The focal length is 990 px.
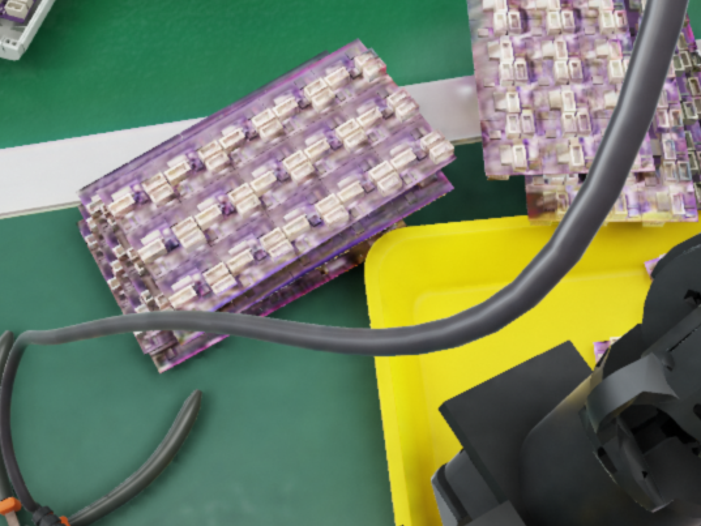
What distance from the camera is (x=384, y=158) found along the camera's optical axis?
448 mm

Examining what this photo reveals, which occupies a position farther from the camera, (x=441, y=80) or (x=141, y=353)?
(x=441, y=80)

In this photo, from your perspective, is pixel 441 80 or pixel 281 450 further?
pixel 441 80

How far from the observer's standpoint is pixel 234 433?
0.47m

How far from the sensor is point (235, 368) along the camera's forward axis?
48.2 centimetres

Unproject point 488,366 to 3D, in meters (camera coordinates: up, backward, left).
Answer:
(-0.050, -0.481, -0.067)

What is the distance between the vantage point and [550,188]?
0.47 m

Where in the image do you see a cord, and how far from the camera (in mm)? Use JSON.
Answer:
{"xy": [652, 28], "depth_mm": 125}

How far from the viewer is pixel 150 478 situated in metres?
0.45

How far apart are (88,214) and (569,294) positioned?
9.45 inches

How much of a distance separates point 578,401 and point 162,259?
0.20 meters

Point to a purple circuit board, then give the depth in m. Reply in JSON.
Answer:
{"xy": [4, 0], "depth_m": 0.533}

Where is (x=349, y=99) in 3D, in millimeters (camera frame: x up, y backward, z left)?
(76, -460, 1)

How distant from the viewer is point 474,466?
0.35 m

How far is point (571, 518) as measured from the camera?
32.5 centimetres

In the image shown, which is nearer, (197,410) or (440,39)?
(197,410)

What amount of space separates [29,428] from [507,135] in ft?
0.87

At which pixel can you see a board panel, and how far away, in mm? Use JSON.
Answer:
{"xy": [298, 132], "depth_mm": 453}

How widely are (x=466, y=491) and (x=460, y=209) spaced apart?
190 millimetres

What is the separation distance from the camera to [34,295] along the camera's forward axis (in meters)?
0.50
